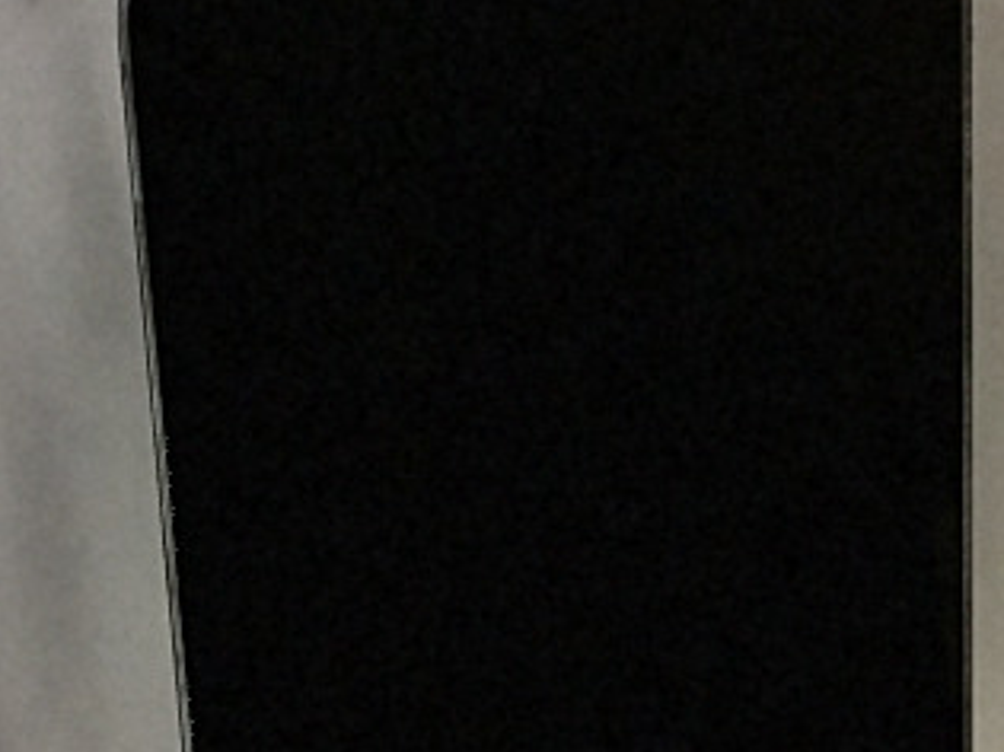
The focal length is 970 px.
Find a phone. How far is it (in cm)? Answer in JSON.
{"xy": [425, 597], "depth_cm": 8.5}
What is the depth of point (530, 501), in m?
0.08
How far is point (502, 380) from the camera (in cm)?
8.3
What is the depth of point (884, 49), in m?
0.08
